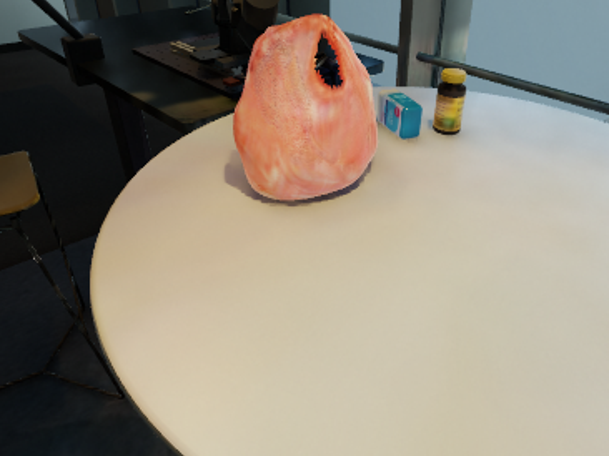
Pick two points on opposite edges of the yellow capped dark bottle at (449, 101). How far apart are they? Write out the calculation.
Real size ≈ 8.8 cm
Edge pixels: (444, 134), (453, 83)
Apparent size = √((453 − 444)² + (134 − 83)²) = 52 px
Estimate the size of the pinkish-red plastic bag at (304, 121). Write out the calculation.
Real size ≈ 22.0 cm
Edge pixels: (281, 25), (323, 194)
Apparent size = √((323 − 281)² + (194 − 25)²) = 174 px
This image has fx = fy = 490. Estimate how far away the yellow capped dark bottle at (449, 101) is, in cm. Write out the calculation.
Depth = focal length × real size ÷ apparent size = 490 × 8.8 ÷ 52 = 82.9 cm
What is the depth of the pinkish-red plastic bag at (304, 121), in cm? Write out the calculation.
Depth = focal length × real size ÷ apparent size = 490 × 22.0 ÷ 174 = 62.0 cm
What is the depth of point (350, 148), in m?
0.65
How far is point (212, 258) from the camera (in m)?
0.55
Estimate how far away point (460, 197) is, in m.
0.69
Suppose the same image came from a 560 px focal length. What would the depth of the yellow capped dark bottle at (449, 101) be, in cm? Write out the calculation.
Depth = focal length × real size ÷ apparent size = 560 × 8.8 ÷ 52 = 94.8 cm
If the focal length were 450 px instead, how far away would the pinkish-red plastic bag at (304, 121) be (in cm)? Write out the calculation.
Depth = focal length × real size ÷ apparent size = 450 × 22.0 ÷ 174 = 56.9 cm
